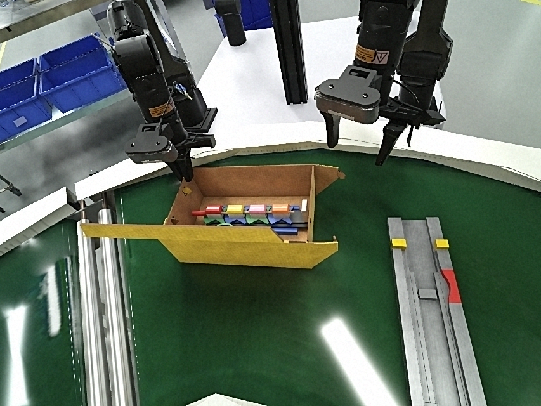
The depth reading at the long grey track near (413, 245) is 53 centimetres.
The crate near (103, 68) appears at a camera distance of 191 centimetres.
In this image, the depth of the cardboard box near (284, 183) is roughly 62 centimetres.
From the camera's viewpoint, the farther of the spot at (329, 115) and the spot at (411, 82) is the spot at (411, 82).
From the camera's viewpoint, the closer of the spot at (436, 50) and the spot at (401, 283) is the spot at (401, 283).
